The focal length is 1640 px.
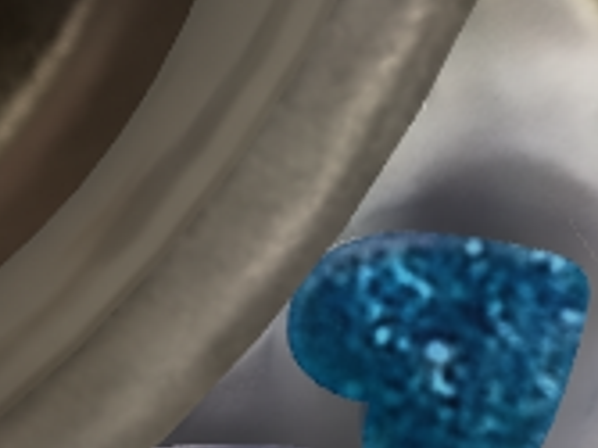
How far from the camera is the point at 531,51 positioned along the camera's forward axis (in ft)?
0.689

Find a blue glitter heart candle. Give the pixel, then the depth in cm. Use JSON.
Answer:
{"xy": [442, 417], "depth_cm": 21.3}

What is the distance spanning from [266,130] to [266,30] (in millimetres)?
17

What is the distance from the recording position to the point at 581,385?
8.94 inches

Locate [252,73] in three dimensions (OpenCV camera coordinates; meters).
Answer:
(-0.003, -0.008, 0.092)

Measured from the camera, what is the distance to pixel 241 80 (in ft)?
0.308

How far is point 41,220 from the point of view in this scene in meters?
0.140

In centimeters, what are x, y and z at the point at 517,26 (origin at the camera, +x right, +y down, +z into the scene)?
(2.7, -2.5, 20.8)

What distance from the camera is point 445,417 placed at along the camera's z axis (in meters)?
0.213

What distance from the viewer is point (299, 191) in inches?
3.12

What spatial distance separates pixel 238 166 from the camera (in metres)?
0.079

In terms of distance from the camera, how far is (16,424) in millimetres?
79
